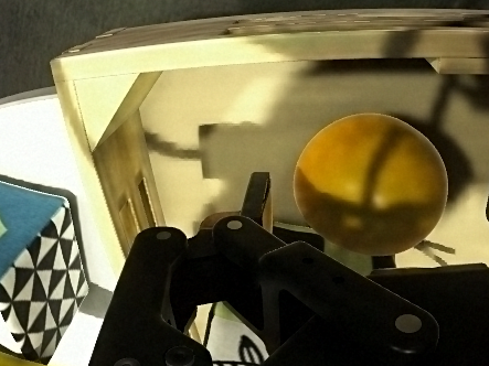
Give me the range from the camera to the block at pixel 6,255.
0.168 metres

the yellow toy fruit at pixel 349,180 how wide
0.059 metres

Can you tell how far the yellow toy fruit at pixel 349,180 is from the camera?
0.150 metres

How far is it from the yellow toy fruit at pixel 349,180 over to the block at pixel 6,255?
0.162 metres

